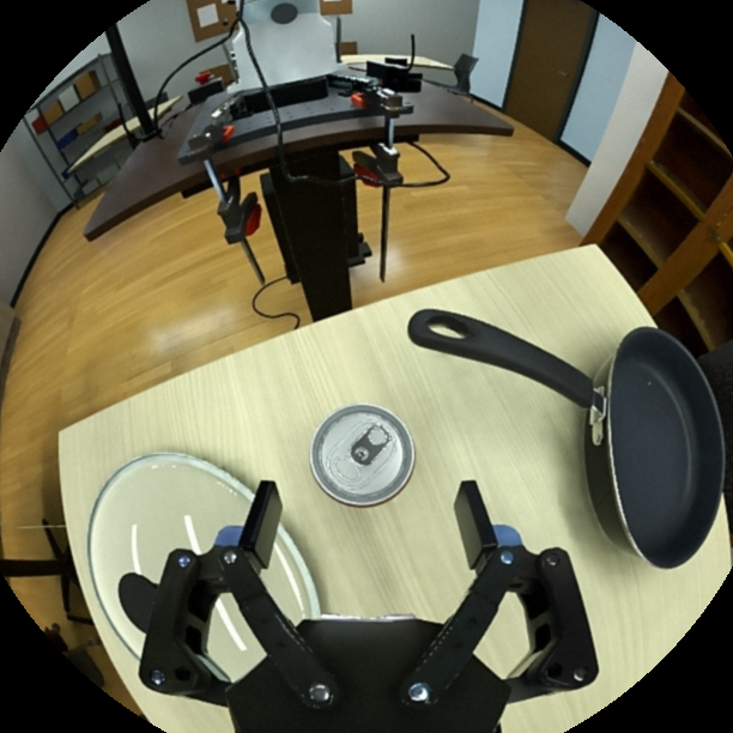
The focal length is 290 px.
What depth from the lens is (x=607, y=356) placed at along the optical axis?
0.911ft

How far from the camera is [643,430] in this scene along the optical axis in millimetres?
233

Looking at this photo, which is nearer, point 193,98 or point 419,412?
point 419,412

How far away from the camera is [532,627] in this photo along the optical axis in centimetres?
6.4

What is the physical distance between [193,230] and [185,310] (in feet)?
2.248

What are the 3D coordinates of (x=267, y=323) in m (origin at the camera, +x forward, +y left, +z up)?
(1.139, 0.407, 0.174)

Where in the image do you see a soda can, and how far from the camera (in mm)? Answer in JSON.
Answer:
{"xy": [341, 455], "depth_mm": 144}

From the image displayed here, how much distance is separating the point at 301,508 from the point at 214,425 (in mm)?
114

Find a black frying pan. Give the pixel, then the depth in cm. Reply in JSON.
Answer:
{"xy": [652, 519], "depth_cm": 18.7}

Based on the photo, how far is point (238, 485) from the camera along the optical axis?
0.712 ft

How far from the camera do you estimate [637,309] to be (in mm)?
311

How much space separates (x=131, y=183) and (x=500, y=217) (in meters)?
1.758

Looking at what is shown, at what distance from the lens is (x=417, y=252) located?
1297 millimetres

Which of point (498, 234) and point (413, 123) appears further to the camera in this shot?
point (498, 234)

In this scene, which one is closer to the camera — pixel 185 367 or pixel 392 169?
pixel 392 169

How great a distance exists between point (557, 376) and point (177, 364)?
130.2cm

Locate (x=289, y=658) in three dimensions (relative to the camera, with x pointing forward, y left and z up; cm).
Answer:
(4.8, 2.1, -7.9)

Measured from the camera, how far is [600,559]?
0.183m

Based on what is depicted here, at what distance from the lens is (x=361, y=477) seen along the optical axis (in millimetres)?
140
